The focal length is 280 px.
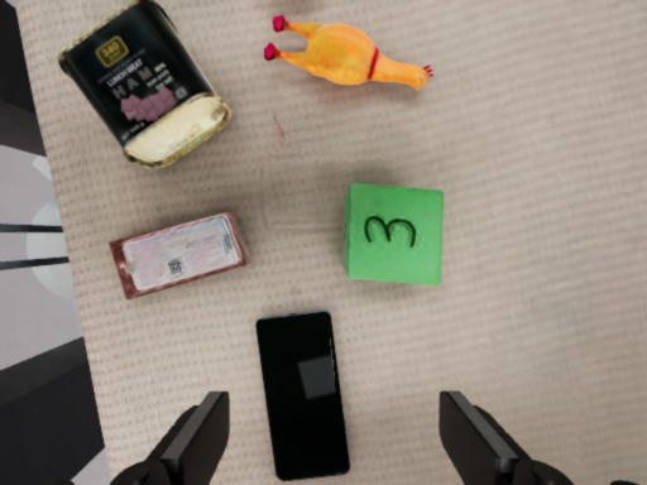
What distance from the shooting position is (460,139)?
10.95 inches

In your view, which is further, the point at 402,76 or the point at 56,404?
the point at 56,404

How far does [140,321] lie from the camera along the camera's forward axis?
28.6 centimetres

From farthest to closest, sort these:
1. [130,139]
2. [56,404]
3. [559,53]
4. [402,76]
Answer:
[56,404] > [559,53] > [402,76] > [130,139]

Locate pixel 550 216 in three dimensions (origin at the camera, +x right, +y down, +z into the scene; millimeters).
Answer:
(224, -26, 279)

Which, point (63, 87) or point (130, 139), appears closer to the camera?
point (130, 139)

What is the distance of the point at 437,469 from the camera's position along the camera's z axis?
11.28 inches

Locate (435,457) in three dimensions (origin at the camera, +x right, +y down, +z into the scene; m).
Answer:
(0.113, 0.218, 0.286)

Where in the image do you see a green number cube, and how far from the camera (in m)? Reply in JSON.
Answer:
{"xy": [372, 245], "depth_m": 0.211}

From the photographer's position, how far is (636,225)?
0.28 metres

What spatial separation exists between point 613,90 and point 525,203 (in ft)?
0.45

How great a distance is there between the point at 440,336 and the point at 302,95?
276 mm

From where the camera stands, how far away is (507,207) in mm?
279

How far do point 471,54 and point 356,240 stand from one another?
0.23 metres

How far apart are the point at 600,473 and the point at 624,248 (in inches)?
8.96

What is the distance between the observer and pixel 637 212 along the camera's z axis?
278mm

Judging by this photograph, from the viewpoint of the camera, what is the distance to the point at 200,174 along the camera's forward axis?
0.924ft

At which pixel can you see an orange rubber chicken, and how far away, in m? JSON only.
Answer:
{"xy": [356, 58], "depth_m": 0.238}

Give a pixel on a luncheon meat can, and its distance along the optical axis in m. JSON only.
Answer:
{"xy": [134, 78], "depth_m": 0.221}

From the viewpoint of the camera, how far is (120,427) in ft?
0.95

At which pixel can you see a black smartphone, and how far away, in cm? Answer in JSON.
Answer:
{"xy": [315, 454], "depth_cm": 27.7}
